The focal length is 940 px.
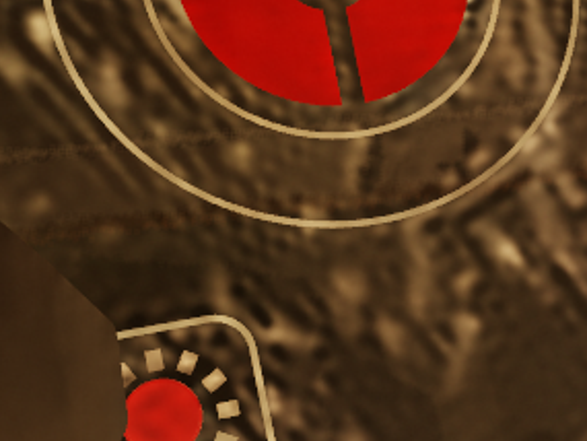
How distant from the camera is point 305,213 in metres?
0.15

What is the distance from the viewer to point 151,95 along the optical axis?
15.7cm

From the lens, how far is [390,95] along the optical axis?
16.0 centimetres

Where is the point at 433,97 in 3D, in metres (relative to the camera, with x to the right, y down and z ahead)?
(0.024, -0.021, 0.160)

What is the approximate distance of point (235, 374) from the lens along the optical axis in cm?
14.7

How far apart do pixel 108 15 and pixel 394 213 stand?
0.06 metres

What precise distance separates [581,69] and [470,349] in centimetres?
5.4

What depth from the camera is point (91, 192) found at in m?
0.15

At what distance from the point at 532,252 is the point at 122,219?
0.218ft

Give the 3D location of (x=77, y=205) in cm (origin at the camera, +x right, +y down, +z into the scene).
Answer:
(-3.3, -0.2, 15.2)

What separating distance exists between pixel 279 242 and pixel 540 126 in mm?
49

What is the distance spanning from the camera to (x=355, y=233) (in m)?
0.15

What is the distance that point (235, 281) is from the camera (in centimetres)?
15.1

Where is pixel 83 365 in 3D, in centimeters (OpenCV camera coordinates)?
(-1.9, 1.3, 8.7)

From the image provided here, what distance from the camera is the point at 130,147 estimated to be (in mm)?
155

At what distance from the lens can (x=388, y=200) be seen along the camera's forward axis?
15.5 cm
